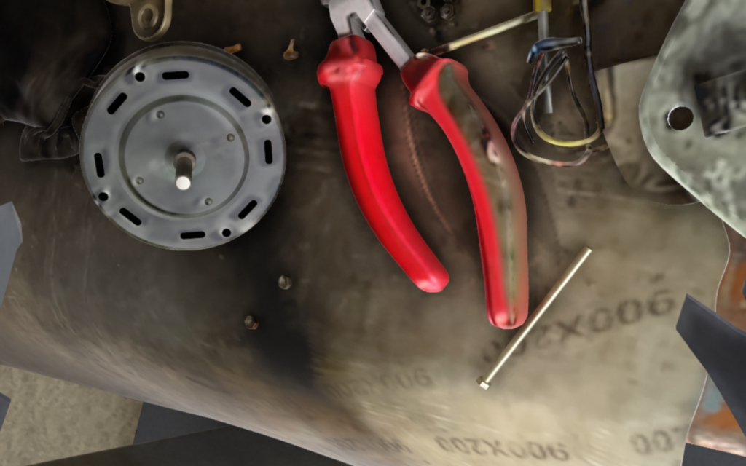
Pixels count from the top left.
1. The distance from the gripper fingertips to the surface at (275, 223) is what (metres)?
0.34 metres
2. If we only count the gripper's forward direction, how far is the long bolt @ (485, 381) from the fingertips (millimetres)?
146 millimetres
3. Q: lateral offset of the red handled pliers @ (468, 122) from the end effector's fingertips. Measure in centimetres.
right by 4 centimetres
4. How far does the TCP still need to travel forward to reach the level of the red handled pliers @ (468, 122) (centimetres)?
22 centimetres
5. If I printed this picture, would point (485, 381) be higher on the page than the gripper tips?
no
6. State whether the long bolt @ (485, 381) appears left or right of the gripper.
right
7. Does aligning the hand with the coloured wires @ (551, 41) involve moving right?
yes
